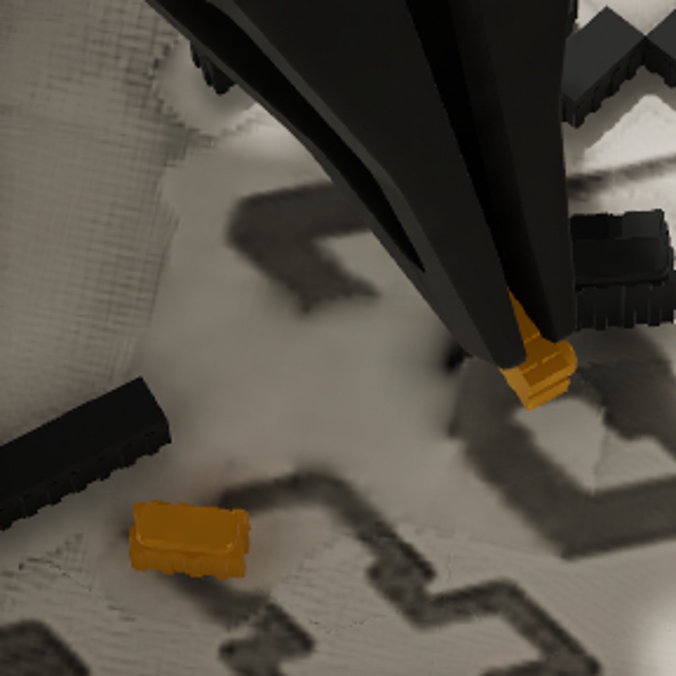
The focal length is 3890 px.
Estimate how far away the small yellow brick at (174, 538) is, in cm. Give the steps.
Actual span ≈ 1.5 cm
Endpoints: (129, 534), (248, 545)
Span in pixels = √((248 - 129)² + (545 - 534)²) = 120 px
Distance = focal length · actual span / span in pixels = 3890 · 1.5 / 120 = 48.6 cm
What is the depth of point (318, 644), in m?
0.501
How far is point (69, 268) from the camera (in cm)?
52.6
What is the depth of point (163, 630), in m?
0.502
